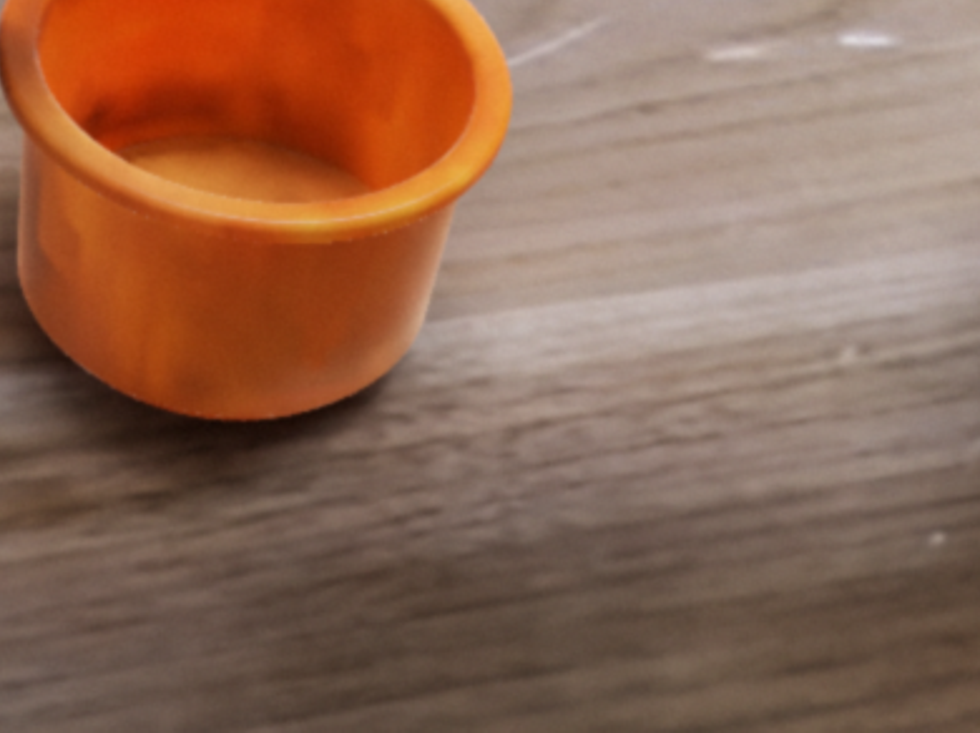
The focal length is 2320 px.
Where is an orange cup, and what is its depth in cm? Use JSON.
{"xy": [320, 111], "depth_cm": 30.6}
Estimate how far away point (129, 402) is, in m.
0.28
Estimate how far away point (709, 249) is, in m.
0.32
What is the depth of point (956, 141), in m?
0.35
